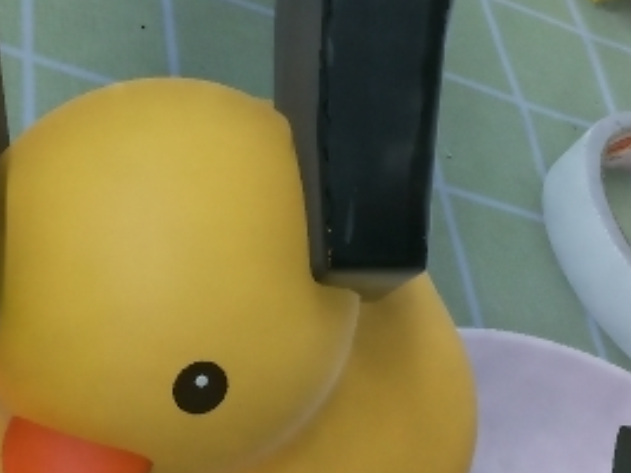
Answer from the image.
In camera coordinates, the point at (150, 344) has a depth of 8.5 cm.
Relative to the camera, the point at (38, 216) sits at a depth of 8.6 cm.
The scene depth at the point at (237, 332) is 8.6 cm.
The scene depth at the point at (244, 185) is 8.8 cm.
The distance separating the point at (140, 282) and the point at (244, 185) is roughly 0.9 cm.
